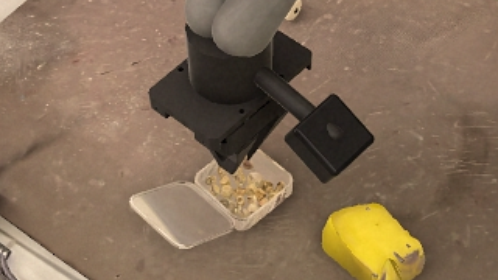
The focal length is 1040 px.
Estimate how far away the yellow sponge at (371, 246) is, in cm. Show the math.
Physical span: about 5.0 cm
Edges: (348, 270), (396, 222)
Span in pixels = sqrt((396 - 348)^2 + (270 - 222)^2) = 68 px
Depth = focal length * physical span / span in pixels = 1040 * 5.0 / 68 = 76.5 cm
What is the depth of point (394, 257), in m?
0.74
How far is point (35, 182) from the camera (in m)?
0.83
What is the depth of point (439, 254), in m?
0.77
